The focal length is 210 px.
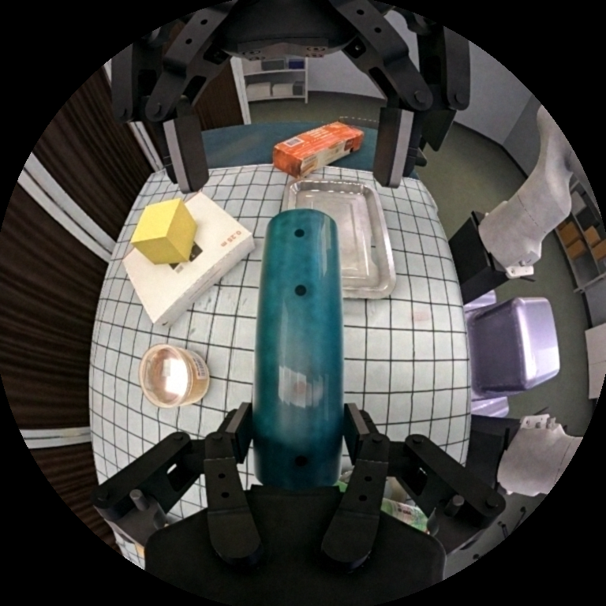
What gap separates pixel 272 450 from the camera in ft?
0.28

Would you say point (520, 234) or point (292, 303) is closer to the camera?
point (292, 303)

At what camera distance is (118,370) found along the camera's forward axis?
0.878 feet

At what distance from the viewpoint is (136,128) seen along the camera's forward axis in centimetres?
39.6

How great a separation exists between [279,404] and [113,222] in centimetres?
65.0

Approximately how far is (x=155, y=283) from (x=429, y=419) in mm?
465

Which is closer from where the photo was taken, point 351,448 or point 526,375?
point 351,448

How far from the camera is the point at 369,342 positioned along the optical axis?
29.0 centimetres

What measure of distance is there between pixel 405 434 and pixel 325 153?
0.54 meters

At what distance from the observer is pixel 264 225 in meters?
0.36

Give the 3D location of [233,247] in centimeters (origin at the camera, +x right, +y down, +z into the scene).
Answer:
(-10.1, -8.2, 29.6)

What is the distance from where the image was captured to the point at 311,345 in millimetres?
102

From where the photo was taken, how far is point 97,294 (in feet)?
1.17

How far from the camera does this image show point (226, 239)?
30.1 cm

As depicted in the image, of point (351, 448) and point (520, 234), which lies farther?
point (520, 234)

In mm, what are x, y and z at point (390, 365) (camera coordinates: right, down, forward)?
(125, 89, 278)

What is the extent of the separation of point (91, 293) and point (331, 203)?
1.927ft
